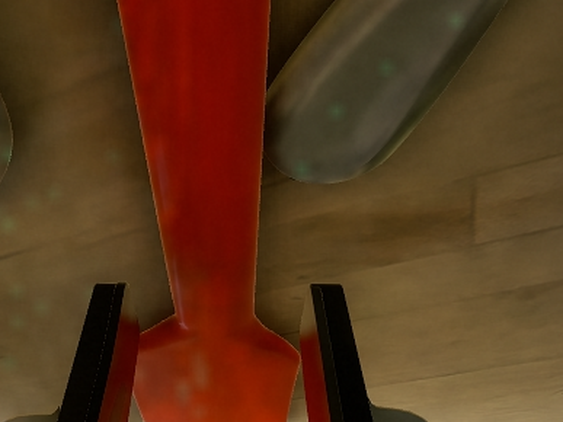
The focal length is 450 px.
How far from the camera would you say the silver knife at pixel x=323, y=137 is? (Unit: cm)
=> The camera is 7.8 centimetres from the silver knife at pixel x=323, y=137.
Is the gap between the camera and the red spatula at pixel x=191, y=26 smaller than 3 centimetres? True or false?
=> False
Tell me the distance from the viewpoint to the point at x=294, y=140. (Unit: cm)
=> It's about 7.8 centimetres away.
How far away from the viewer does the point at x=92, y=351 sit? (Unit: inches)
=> About 3.1 inches.
